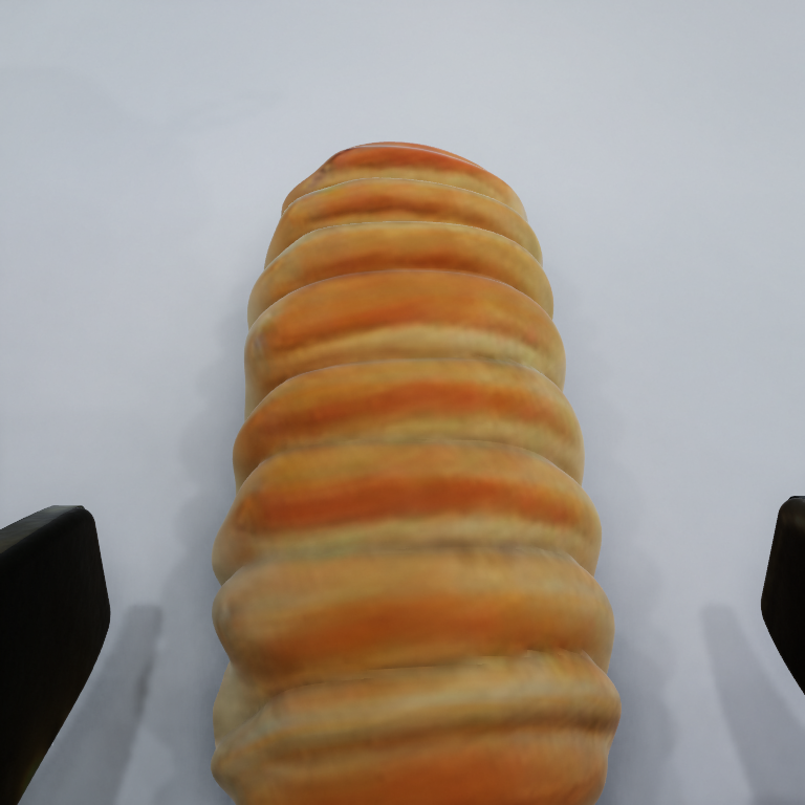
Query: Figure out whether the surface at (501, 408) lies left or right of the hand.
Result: right
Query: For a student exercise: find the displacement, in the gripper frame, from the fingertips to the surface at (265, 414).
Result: left: 0.028 m, up: 0.016 m and forward: 0.018 m
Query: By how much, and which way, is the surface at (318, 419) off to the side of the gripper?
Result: left: 0.019 m
